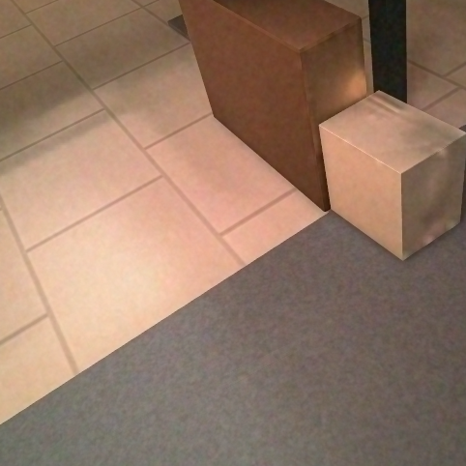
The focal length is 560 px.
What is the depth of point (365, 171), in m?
0.837
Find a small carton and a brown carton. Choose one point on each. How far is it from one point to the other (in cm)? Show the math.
Small carton: at (405, 189), depth: about 79.1 cm
Brown carton: at (234, 22), depth: about 91.4 cm
Difference across the image: about 37.1 cm
Depth difference = 91.4 - 79.1 = 12.3 cm
Total distance = sqrt(difference across the image^2 + depth difference^2) = sqrt(37.1^2 + 12.3^2) = 39.1 cm
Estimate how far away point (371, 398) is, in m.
0.748
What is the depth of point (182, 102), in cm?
135.7
